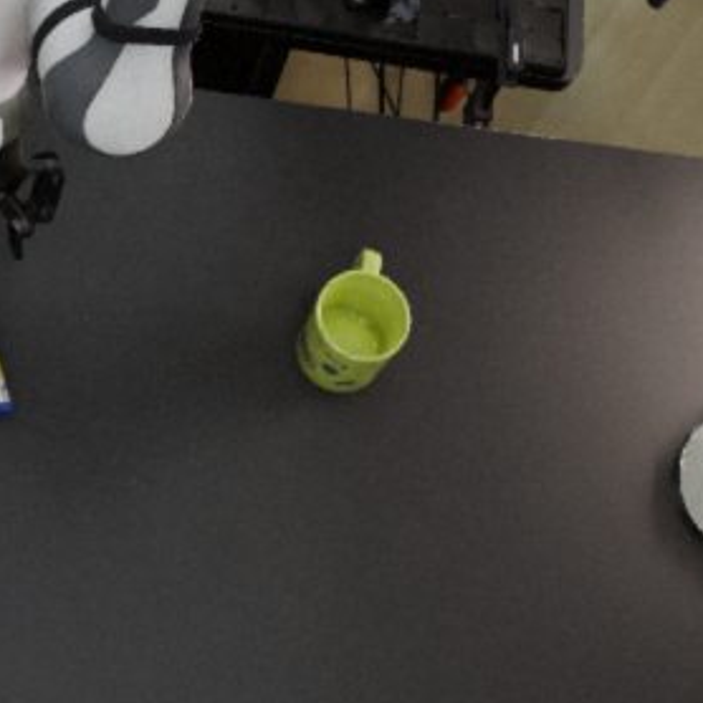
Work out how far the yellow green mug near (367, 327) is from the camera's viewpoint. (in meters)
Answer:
Estimated at 1.45 meters.
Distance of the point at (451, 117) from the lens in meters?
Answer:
Roughly 2.42 meters from the viewpoint.
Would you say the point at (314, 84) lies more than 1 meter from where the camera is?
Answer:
yes
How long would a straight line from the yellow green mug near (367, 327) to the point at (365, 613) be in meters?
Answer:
I'd say 0.27 meters.
